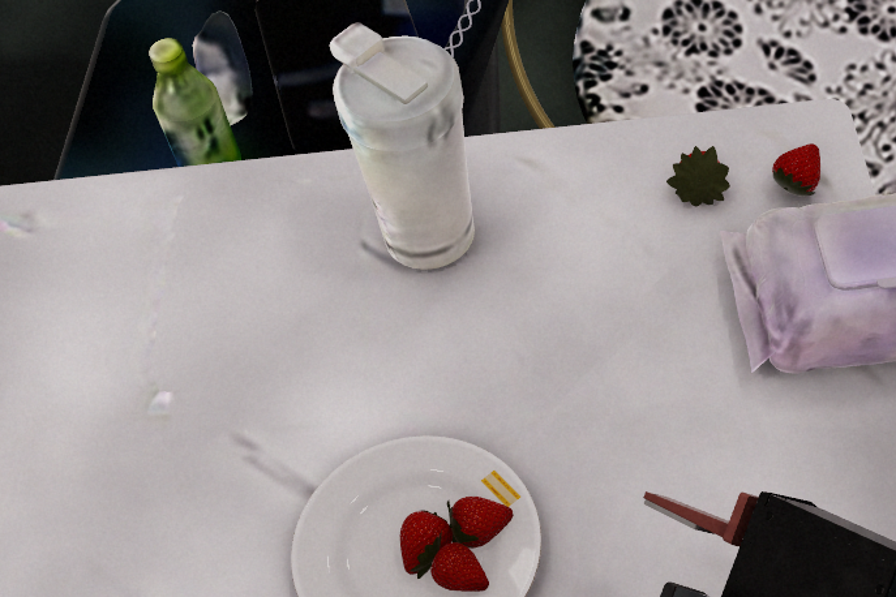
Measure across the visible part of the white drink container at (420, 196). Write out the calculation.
Real size ~ 6.8 cm
Endpoints: (373, 206), (469, 186)
Size in pixels = sqrt((469 - 373)**2 + (206 - 186)**2) = 98 px
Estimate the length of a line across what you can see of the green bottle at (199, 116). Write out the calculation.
Real size ~ 6.2 cm
Endpoints: (163, 130), (223, 107)
Size in pixels = sqrt((223 - 163)**2 + (130 - 107)**2) = 64 px
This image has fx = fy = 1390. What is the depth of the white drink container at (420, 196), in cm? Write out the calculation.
Distance from the camera = focal length * real size / size in pixels = 1390 * 6.8 / 98 = 96.4 cm
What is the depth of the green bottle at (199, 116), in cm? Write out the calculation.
Distance from the camera = focal length * real size / size in pixels = 1390 * 6.2 / 64 = 134.7 cm
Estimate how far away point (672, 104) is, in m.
1.42
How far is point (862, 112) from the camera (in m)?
1.40
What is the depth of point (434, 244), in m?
0.97
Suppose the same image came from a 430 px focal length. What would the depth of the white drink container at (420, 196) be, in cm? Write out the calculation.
Distance from the camera = focal length * real size / size in pixels = 430 * 6.8 / 98 = 29.8 cm
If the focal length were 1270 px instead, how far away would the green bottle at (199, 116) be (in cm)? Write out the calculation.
Distance from the camera = focal length * real size / size in pixels = 1270 * 6.2 / 64 = 123.0 cm
